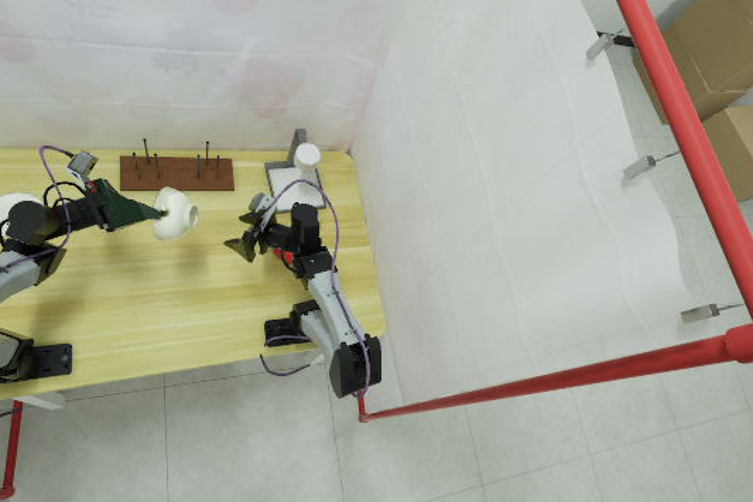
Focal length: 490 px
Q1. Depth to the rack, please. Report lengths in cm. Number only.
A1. 132.6

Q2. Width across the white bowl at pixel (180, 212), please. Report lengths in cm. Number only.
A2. 8.4

